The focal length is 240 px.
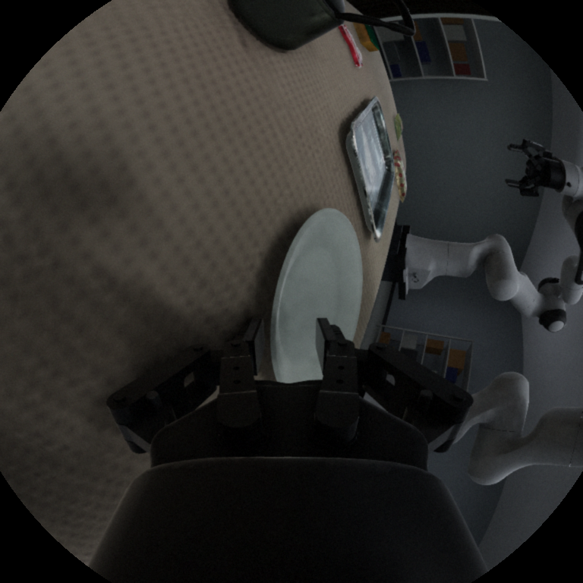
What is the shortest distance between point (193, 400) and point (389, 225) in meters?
0.546

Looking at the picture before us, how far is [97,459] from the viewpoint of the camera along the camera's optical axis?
0.218 feet

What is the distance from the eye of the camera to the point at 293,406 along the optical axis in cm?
7.1

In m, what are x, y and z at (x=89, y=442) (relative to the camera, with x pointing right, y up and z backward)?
(-0.095, -0.071, -0.065)

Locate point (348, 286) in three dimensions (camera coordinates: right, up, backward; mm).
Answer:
(69, 6, -279)

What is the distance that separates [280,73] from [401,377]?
0.231 meters

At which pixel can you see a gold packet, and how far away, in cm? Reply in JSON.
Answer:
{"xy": [401, 190], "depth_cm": 59.2}

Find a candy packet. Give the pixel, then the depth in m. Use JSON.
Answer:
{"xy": [358, 62], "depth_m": 0.265}

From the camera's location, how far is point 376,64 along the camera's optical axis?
1.369ft

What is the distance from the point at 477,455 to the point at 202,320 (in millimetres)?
556

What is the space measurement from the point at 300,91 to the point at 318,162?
76 mm

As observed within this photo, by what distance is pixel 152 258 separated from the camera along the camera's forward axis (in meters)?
0.094

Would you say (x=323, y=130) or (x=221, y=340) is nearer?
(x=221, y=340)

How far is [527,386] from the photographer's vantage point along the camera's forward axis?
284mm

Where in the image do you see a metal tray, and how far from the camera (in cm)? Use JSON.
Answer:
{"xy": [367, 141], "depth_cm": 32.3}

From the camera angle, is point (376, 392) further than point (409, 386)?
Yes

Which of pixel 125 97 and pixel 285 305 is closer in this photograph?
pixel 125 97

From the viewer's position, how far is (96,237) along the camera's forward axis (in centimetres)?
7.0

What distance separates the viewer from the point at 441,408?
65mm

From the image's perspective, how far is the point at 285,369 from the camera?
0.579 ft
